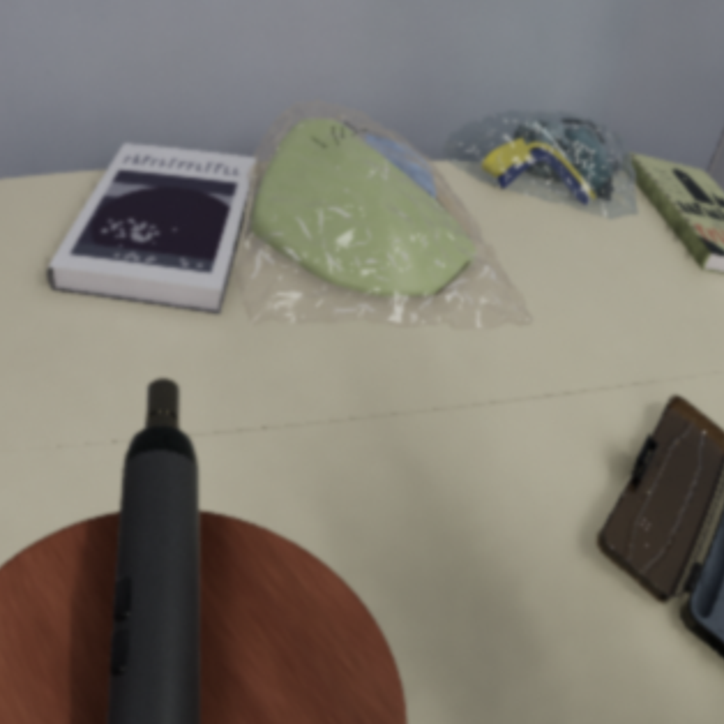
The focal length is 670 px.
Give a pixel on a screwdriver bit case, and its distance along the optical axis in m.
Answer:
(667,552), 0.476 m

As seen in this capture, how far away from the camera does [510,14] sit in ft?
2.73

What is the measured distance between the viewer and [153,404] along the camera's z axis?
145 mm

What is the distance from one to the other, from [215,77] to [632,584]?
0.69 m

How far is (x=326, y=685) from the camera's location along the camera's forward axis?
0.12 meters

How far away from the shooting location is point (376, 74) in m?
0.83

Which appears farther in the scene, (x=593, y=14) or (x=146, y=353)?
(x=593, y=14)

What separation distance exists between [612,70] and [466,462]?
76.0cm

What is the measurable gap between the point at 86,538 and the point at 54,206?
23.77 inches

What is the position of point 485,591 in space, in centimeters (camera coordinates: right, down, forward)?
(8.7, 14.9, 42.9)

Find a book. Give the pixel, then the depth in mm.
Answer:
(148, 243), 572 mm

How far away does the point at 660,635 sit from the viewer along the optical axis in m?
0.43

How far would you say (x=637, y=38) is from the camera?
923 mm

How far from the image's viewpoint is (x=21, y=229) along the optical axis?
599 millimetres

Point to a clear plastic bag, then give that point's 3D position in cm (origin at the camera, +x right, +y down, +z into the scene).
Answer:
[416,257], at (5.1, -9.5, 61.4)

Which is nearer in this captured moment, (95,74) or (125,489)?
(125,489)

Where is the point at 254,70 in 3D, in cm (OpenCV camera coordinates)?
(-11.7, -35.9, 77.0)

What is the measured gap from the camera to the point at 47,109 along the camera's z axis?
2.299 ft

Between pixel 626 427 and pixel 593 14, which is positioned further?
pixel 593 14

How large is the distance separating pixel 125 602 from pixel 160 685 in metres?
0.02
